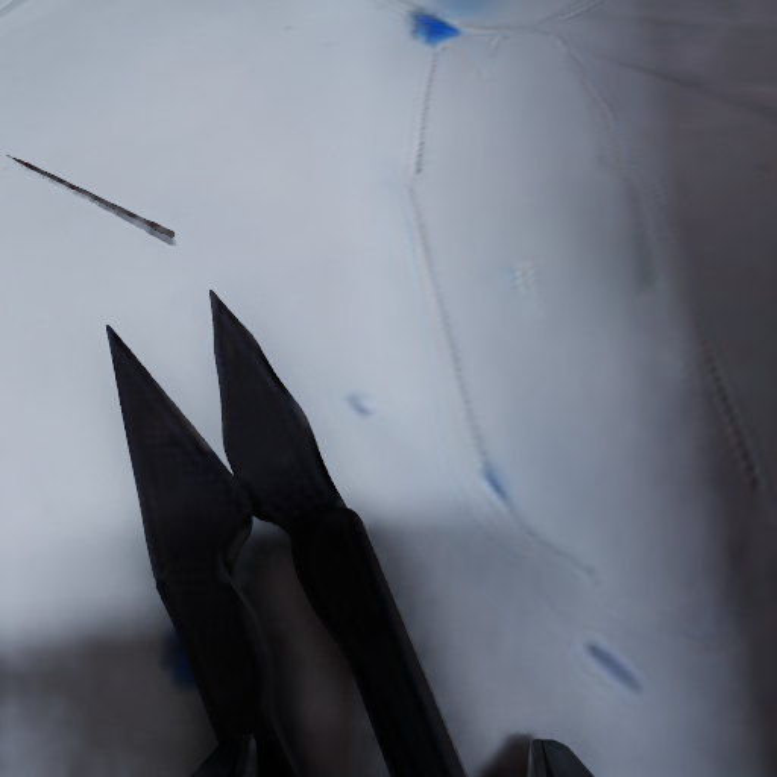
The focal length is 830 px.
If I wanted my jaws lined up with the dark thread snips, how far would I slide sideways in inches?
0.6in to the left

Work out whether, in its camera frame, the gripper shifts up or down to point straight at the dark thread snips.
Up

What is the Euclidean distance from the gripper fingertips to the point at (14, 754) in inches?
2.0in

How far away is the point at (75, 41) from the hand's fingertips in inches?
6.8in

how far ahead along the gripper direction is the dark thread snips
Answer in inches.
1.2in

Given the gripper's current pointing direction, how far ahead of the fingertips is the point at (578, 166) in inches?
3.2in

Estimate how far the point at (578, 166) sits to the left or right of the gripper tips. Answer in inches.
1.4in to the right

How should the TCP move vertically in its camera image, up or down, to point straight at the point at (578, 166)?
Up

